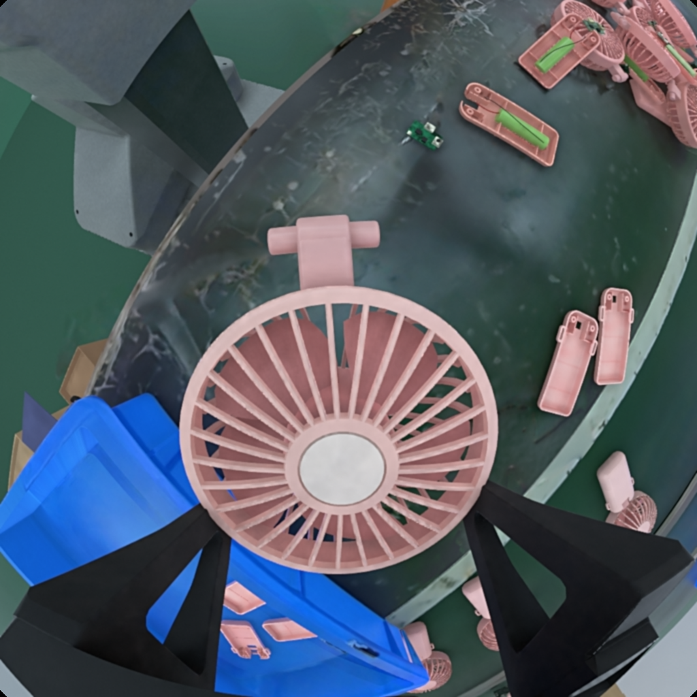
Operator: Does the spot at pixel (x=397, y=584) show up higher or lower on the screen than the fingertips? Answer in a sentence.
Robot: The spot at pixel (x=397, y=584) is lower in the camera image.
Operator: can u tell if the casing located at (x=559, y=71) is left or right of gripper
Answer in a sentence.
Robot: The answer is right.
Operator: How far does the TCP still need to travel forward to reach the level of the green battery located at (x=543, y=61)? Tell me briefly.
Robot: Approx. 17.3 centimeters.
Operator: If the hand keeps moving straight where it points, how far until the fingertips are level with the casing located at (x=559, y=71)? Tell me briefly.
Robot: Approximately 17.8 centimeters.
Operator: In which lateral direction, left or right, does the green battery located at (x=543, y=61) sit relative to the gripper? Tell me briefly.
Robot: Right, that's it.
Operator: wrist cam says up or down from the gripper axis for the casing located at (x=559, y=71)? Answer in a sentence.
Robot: It has to go up to point at the casing located at (x=559, y=71).
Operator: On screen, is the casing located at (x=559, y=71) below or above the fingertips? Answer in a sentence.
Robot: The casing located at (x=559, y=71) appears above the fingertips in the camera image.
